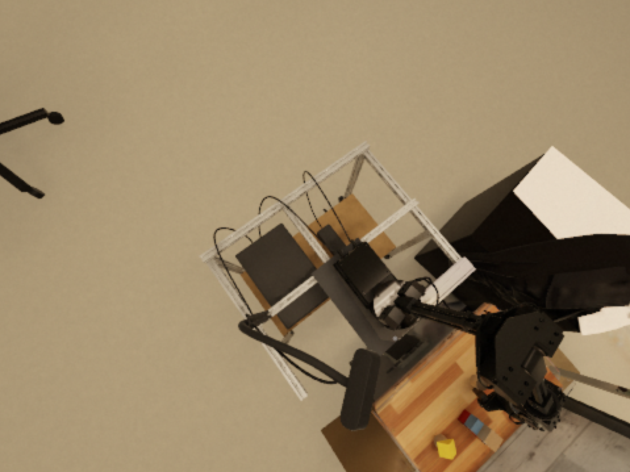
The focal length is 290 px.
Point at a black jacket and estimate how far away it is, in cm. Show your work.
Position in the image: (563, 293)
Edge pixels: (556, 239), (568, 317)
Apparent size = √((568 - 556)² + (317 - 239)²) = 79 px
Physical size ≈ 21.2 cm
Distance = focal length · physical size / apparent size = 290 · 21.2 / 79 = 77.8 cm
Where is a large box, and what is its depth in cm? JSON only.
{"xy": [530, 214], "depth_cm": 86.8}
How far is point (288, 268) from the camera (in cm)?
81.3
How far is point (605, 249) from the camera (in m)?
0.823
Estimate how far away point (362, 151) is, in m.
0.823
